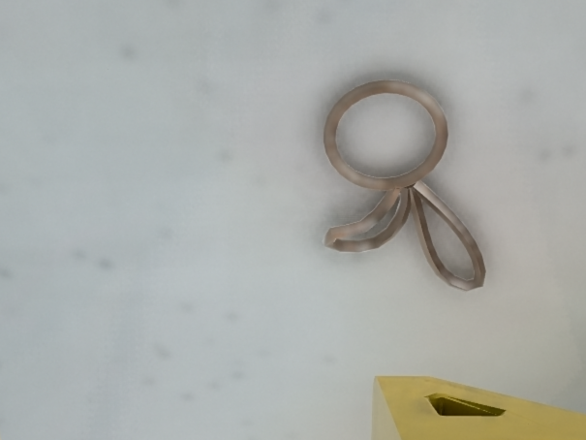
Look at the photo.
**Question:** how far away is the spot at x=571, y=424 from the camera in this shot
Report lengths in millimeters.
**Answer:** Around 66 millimeters.

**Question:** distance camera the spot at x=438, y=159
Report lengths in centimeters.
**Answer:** I'd estimate 14.6 centimeters.

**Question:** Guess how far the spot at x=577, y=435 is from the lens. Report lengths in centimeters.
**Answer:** It's 6.3 centimeters away.

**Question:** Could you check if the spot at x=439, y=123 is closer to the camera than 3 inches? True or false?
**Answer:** False.

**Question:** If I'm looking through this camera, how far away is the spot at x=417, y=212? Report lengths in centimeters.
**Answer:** Estimated at 15.2 centimeters.

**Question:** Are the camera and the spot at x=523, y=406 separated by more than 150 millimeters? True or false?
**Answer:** False.

